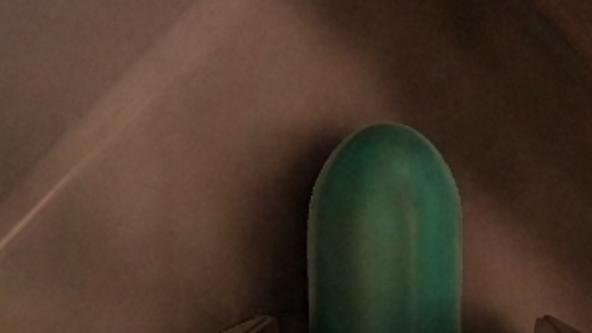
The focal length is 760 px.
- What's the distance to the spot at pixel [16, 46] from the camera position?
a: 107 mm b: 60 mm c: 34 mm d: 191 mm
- a
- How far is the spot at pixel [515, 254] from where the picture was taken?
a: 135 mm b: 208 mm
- a
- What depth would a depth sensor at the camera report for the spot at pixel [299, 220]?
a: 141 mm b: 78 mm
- a
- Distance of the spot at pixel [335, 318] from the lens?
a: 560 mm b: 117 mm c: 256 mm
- b
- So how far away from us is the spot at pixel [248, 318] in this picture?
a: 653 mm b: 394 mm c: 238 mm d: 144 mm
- d
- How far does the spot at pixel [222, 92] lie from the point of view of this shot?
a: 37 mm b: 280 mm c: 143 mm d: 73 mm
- c
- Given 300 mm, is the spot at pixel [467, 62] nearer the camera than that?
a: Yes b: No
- a
